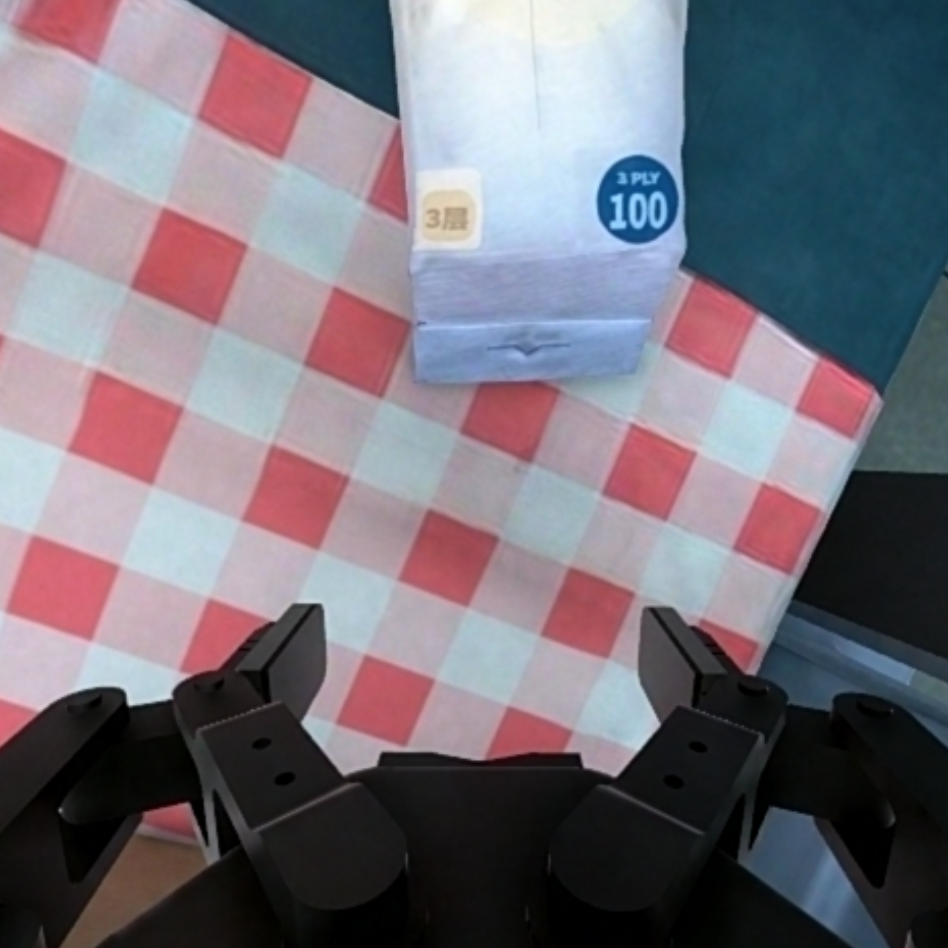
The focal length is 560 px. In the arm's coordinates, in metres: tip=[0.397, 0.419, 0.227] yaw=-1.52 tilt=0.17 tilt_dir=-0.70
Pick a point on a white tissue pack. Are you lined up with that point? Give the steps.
White tissue pack: at (571, 78)
Spot straight below the gripper: (454, 547)
Gap right in the picture ≈ 0.030 m
Gap up in the picture ≈ 0.166 m
Picture right, in the arm's axes = (cos(yaw), sin(yaw)) = (cos(-1.52), sin(-1.52)) = (0.051, -0.999)
Picture up, in the arm's axes = (-sin(yaw), cos(yaw)) = (0.999, 0.051)
Move = gap right × picture right + gap up × picture up = 0.030 × (0.051, -0.999) + 0.166 × (0.999, 0.051) = (0.167, -0.022) m
Target = tip + move = (0.397, 0.419) + (0.167, -0.022) = (0.564, 0.397) m
Distance to move = √(0.167² + (-0.022)²) = 0.168 m
Lined up (within 0.02 m)? 0.168 ≥ 0.02, so no
